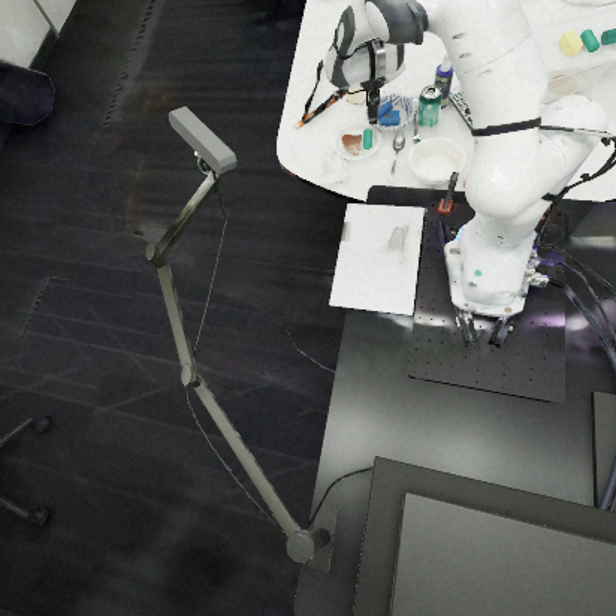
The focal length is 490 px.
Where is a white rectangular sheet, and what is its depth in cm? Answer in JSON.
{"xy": [382, 251], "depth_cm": 121.2}
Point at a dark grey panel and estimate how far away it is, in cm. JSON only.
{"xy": [501, 579], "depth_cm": 81.4}
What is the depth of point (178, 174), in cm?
266.6
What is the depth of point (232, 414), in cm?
204.2
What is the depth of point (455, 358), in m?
1.066
